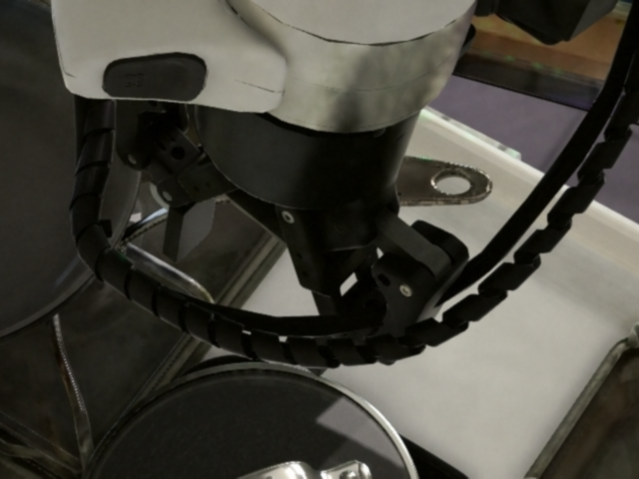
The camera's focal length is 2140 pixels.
Query: Based on this photo, what's the distance between the point at 602,151 and the grate at 81,435?
A. 69 cm B. 124 cm C. 38 cm
Result: C
Query: Could you check which is nearer to the camera, the point at 348,464 or the point at 602,151?
A. the point at 602,151 B. the point at 348,464
Result: A
Query: The point at 240,365: less than 60 cm from camera?
A. No B. Yes
Result: A
Query: Please report the distance between the lens and the grate at 81,435.
A. 59 cm B. 178 cm C. 310 cm D. 102 cm
Result: D
